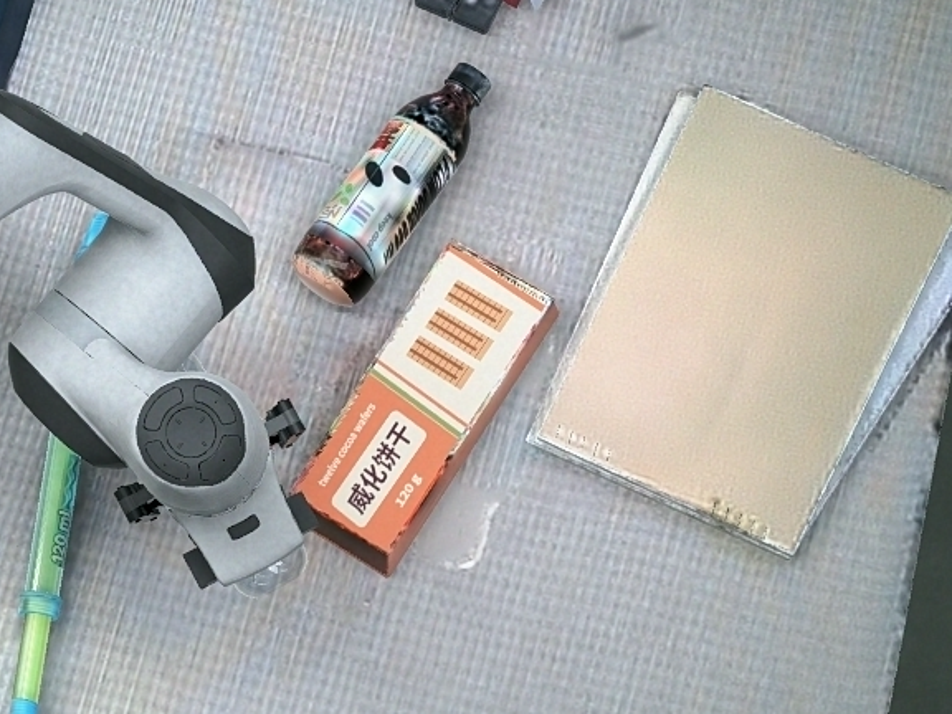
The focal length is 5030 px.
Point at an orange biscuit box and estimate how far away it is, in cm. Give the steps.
Location: (490, 333)
Edge pixels: (333, 545), (508, 271)
Size in the image = √((508 - 333)² + (545 - 271)²) = 325 px
Actual size ≈ 23.5 cm
Depth = focal length × actual size / size in the image = 5030 × 23.5 / 325 = 363.7 cm
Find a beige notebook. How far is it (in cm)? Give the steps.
Location: (766, 304)
Edge pixels: (664, 499), (835, 140)
Size in the image = √((835 - 664)² + (499 - 140)²) = 398 px
Actual size ≈ 29.5 cm
Depth = focal length × actual size / size in the image = 5030 × 29.5 / 398 = 372.8 cm
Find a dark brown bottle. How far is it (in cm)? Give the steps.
Location: (422, 166)
Edge pixels: (315, 293), (462, 87)
Size in the image = √((462 - 315)² + (293 - 87)²) = 253 px
Actual size ≈ 18.6 cm
Depth = focal length × actual size / size in the image = 5030 × 18.6 / 253 = 369.8 cm
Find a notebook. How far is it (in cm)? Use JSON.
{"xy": [665, 136], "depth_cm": 366.6}
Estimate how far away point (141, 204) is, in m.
3.176
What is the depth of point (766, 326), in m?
3.612
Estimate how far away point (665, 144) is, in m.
3.665
